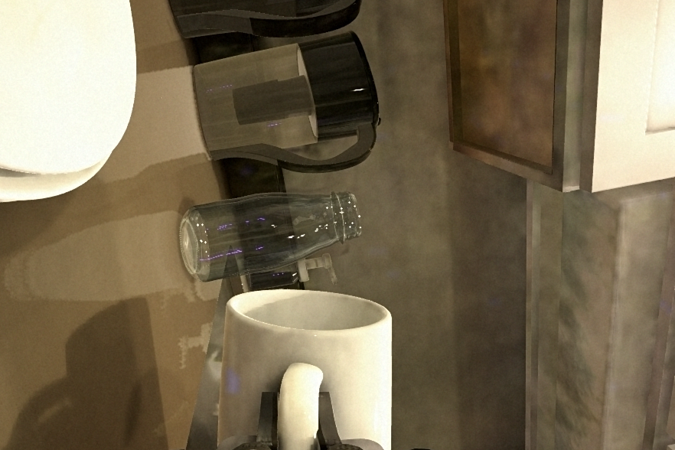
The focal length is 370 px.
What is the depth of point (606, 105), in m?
0.392
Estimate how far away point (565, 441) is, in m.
0.695
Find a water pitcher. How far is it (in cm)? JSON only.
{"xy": [249, 100], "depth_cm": 52.0}
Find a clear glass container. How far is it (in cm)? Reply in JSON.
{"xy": [229, 245], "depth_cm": 32.2}
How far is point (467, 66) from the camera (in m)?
0.638
